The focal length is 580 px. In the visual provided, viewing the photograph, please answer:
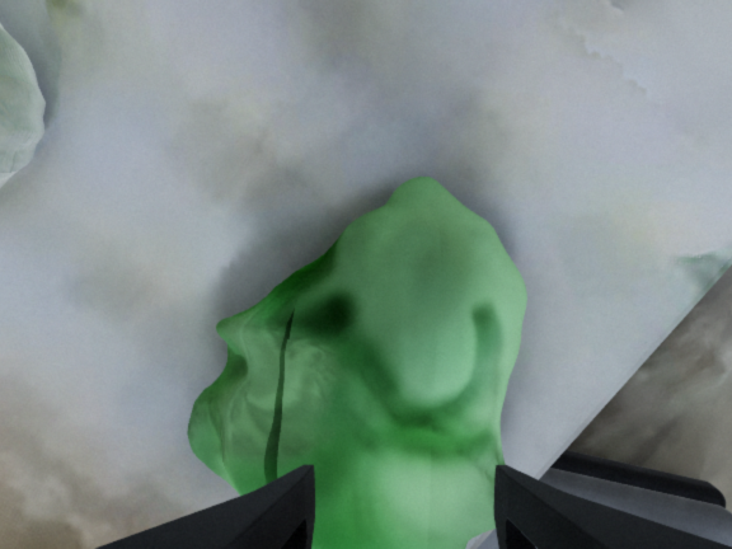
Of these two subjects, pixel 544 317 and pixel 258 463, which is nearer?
pixel 258 463

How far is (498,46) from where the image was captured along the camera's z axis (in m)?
0.234

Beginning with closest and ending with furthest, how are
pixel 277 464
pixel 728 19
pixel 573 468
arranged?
pixel 277 464 < pixel 728 19 < pixel 573 468

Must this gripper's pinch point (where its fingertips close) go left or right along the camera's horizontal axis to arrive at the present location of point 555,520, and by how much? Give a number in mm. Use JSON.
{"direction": "right", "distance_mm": 22}

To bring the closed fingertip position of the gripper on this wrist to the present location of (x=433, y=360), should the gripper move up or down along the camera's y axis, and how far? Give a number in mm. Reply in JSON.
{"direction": "up", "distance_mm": 26}

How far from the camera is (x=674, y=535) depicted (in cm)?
8.3

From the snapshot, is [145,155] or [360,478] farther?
[145,155]

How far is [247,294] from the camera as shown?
0.249 metres

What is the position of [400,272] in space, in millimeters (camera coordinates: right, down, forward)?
(11, -1, 187)

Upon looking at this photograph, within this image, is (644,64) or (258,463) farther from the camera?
(644,64)

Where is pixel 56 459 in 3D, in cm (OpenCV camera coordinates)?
(-13.4, 8.0, 26.0)

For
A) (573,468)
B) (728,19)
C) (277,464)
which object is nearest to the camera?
(277,464)

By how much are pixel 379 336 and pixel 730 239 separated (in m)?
0.161

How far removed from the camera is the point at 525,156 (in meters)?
0.238

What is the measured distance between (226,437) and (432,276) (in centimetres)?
8.6

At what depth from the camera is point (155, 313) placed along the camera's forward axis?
0.824 ft

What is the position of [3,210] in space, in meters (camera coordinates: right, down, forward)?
(-0.150, -0.027, 0.248)

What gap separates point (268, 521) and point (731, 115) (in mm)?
239

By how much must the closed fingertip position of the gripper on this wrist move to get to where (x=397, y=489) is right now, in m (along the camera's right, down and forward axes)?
(0.001, 0.018, 0.047)

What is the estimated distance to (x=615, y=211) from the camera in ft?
0.786

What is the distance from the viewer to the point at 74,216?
0.248 metres

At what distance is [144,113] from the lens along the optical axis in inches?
9.52

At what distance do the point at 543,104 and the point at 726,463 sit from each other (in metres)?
1.070

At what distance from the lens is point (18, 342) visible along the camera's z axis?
255mm

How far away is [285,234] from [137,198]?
62mm

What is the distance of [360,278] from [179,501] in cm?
14.5

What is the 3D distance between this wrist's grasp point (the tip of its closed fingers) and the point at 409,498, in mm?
53
